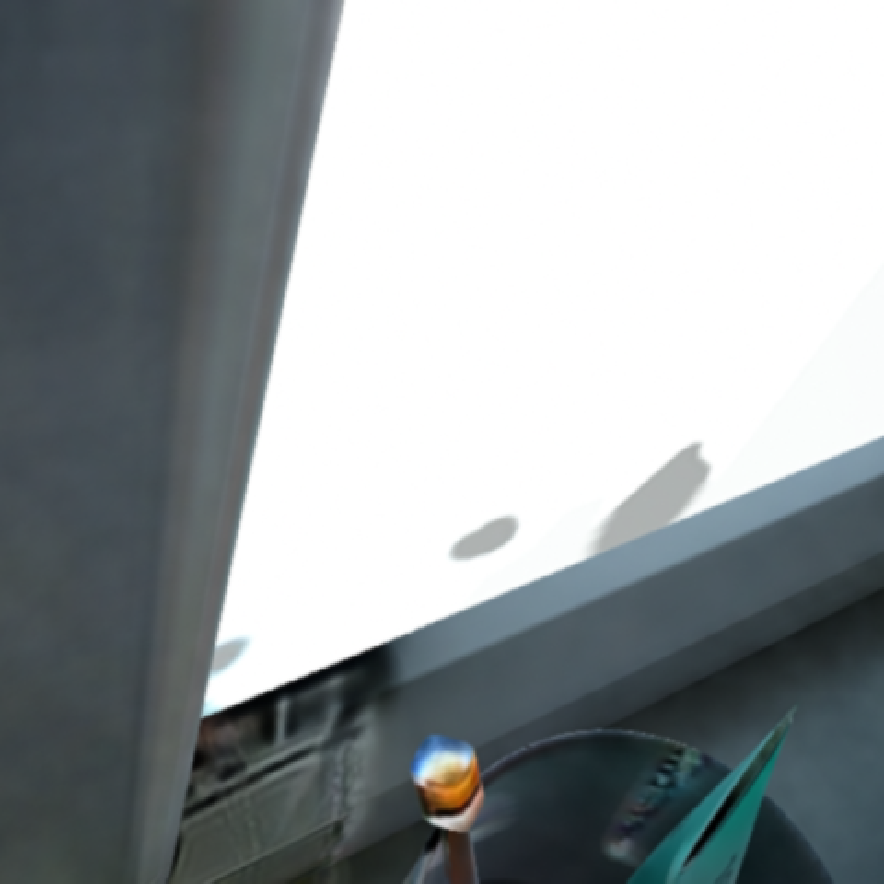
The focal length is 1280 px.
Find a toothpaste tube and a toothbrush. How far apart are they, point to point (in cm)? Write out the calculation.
Toothpaste tube: pixel (717, 840), depth: about 28.5 cm
Toothbrush: pixel (455, 790), depth: about 27.0 cm
Offset in the image plane: about 5.9 cm
Depth offset = 28.5 - 27.0 = 1.5 cm
Distance = sqrt(offset in the image plane^2 + depth offset^2) = sqrt(5.9^2 + 1.5^2) = 6.1 cm
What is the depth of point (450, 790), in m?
0.270
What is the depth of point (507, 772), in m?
0.326
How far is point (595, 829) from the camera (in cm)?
38.9
